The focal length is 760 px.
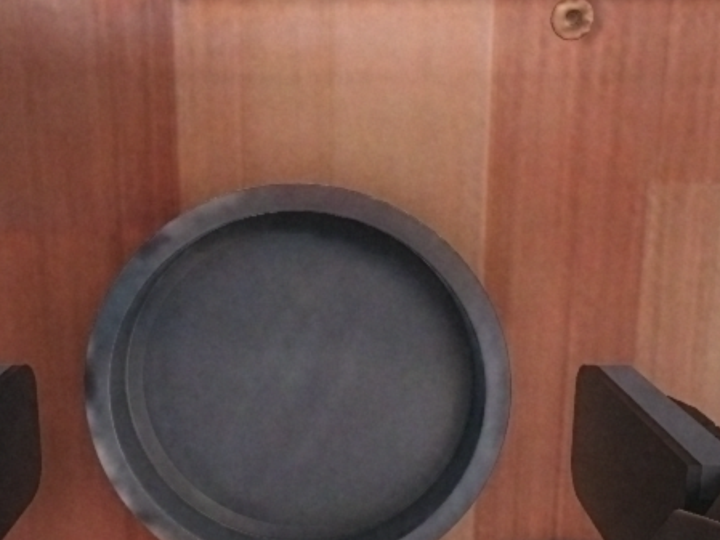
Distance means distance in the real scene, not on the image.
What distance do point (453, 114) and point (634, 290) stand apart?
49 millimetres

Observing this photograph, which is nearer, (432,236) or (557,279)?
(432,236)

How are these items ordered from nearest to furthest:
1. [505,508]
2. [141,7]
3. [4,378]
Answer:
[4,378]
[141,7]
[505,508]

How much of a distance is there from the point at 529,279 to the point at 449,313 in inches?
1.24

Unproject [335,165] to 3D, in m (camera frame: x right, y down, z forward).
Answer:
(-0.005, -0.020, 0.143)

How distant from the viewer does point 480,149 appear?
0.469 feet

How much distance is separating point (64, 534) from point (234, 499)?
5.1 centimetres

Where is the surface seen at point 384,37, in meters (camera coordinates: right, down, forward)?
(0.004, -0.043, 0.138)

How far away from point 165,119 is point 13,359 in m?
0.057

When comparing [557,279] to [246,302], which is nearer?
[246,302]

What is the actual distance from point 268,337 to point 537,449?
0.066 meters

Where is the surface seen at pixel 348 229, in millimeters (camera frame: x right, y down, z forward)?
(-2, -6, 120)

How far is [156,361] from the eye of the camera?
124 millimetres

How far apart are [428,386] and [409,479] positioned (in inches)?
0.66

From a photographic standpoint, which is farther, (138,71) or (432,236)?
(138,71)

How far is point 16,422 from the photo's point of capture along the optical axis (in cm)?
11.1

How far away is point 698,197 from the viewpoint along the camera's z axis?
0.146 m

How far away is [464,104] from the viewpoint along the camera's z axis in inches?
5.56

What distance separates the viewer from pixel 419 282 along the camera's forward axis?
122 mm

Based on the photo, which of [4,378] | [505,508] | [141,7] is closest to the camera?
[4,378]

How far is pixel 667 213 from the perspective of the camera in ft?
0.482

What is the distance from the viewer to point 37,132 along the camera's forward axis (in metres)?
0.140

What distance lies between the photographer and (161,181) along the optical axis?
0.142 m
